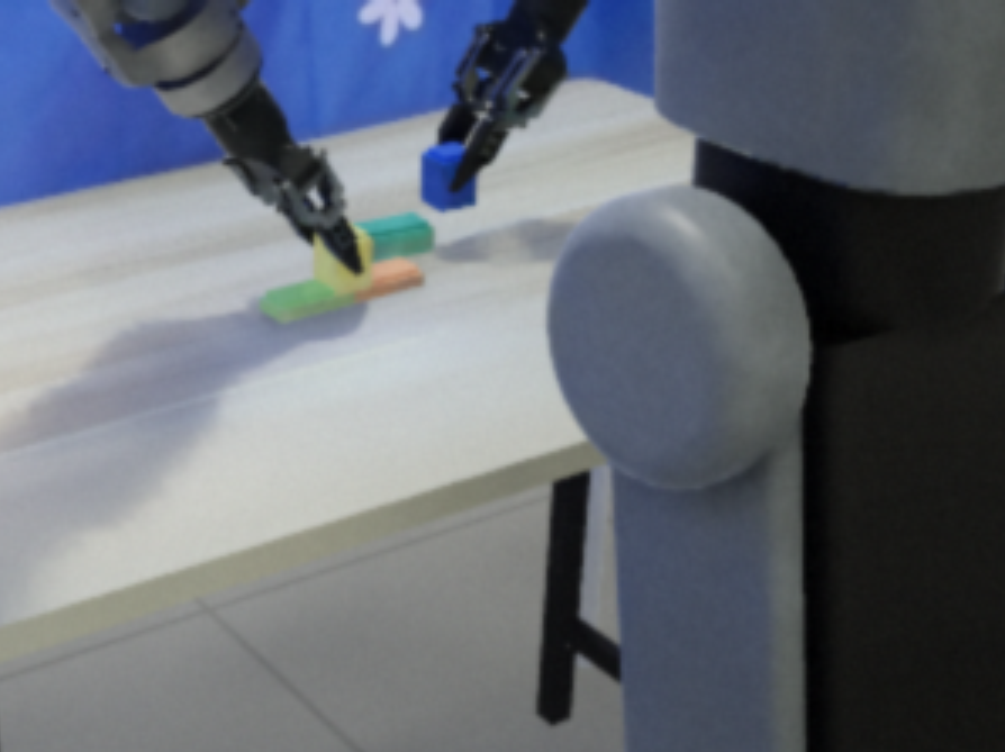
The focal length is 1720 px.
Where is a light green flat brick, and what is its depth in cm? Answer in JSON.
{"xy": [284, 301], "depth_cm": 124.4}
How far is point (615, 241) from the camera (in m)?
0.793
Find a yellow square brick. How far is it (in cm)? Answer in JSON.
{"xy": [322, 271], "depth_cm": 127.1}
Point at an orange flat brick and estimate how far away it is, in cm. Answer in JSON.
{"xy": [406, 271], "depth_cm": 129.2}
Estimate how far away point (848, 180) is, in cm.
73.4
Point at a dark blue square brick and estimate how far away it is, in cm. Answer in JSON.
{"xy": [443, 166], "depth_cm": 130.4}
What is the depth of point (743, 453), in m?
0.780
